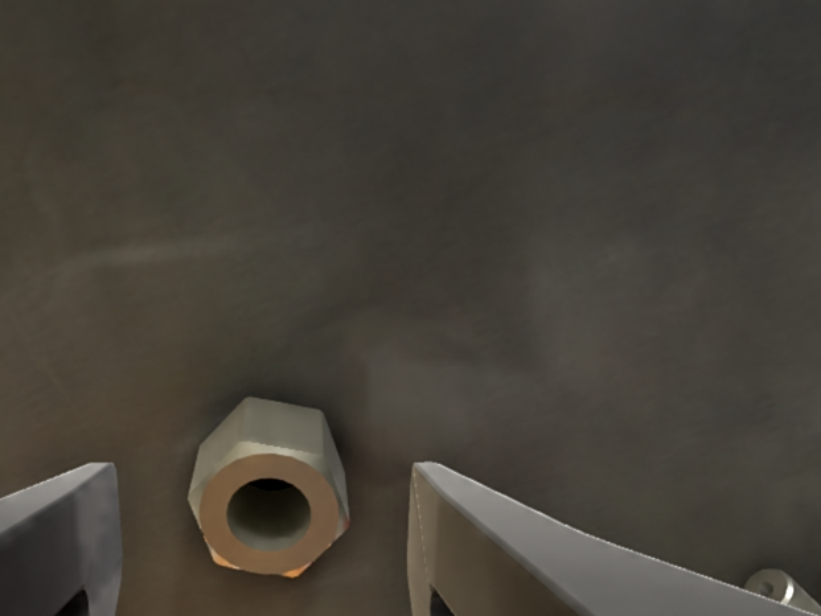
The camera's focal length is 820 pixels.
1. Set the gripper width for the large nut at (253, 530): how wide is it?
0.8 inches
